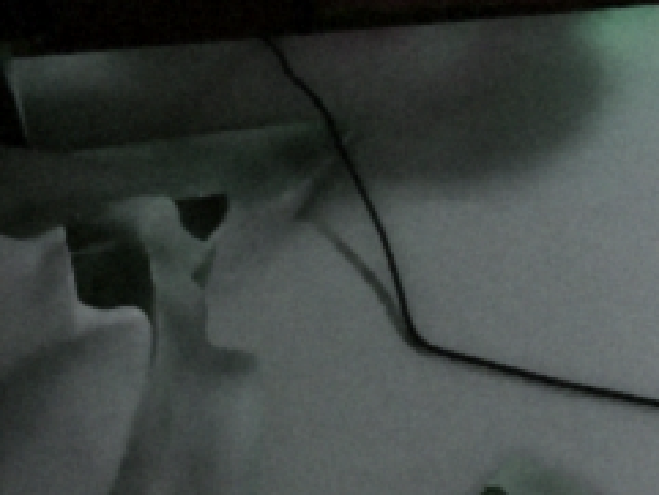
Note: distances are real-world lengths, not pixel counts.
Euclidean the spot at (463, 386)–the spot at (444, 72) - 0.214 m
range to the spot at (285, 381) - 0.734 m
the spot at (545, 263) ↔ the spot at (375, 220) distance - 0.099 m
